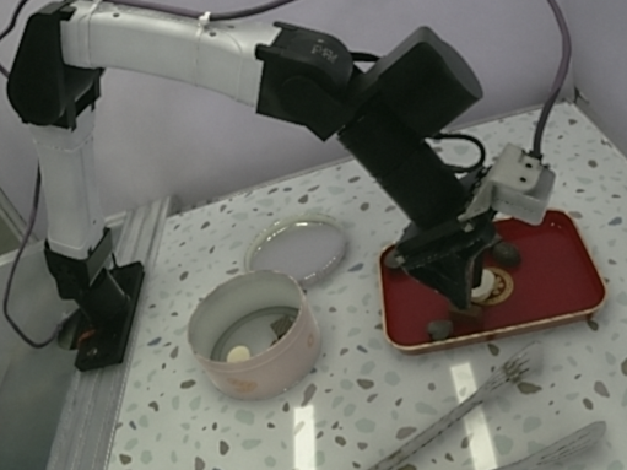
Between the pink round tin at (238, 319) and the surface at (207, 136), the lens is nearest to the pink round tin at (238, 319).
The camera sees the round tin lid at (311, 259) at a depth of 72.8 cm.
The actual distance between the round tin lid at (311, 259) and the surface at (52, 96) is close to 38.8 cm.
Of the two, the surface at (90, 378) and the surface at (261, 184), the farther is the surface at (261, 184).
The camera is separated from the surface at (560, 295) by 55.4 cm.
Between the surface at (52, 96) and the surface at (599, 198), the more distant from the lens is the surface at (599, 198).
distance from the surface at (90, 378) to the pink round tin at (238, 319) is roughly 21.5 cm
